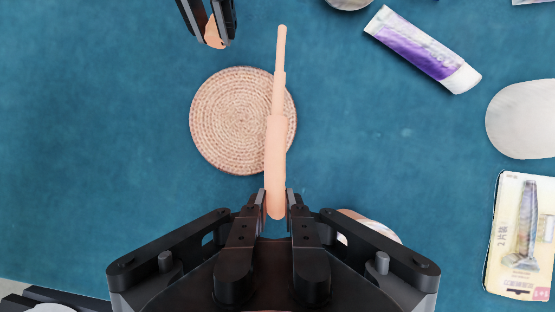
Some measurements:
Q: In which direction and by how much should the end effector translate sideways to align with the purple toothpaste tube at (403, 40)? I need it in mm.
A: right by 180
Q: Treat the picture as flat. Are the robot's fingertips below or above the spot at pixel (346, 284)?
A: above
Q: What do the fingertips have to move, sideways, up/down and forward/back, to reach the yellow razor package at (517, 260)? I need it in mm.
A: right by 349 / down by 125 / forward by 73
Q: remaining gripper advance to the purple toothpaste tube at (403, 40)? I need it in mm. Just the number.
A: 119
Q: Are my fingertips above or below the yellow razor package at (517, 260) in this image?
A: above
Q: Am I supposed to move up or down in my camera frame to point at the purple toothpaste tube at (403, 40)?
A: up
